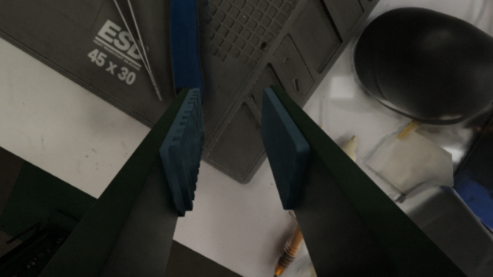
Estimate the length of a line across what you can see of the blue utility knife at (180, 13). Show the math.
Actual span ≈ 2.0 cm
Edges: (169, 14), (198, 13)
Span in pixels = sqrt((198 - 169)^2 + (14 - 13)^2) = 29 px
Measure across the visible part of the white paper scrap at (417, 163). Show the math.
Actual span ≈ 4.9 cm
Edges: (396, 187), (435, 144)
Span in pixels = sqrt((435 - 396)^2 + (187 - 144)^2) = 58 px
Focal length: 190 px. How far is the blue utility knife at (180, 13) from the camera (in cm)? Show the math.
Depth = focal length * actual span / span in pixels = 190 * 2.0 / 29 = 13.1 cm
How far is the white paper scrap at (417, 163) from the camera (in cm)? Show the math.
Depth = focal length * actual span / span in pixels = 190 * 4.9 / 58 = 16.1 cm
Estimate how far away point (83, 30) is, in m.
0.15
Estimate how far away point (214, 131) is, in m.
0.16
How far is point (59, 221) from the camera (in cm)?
70.4
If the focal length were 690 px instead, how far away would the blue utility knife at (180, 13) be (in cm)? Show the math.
Depth = focal length * actual span / span in pixels = 690 * 2.0 / 29 = 47.6 cm
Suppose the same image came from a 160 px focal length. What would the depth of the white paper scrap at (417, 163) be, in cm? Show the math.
Depth = focal length * actual span / span in pixels = 160 * 4.9 / 58 = 13.5 cm
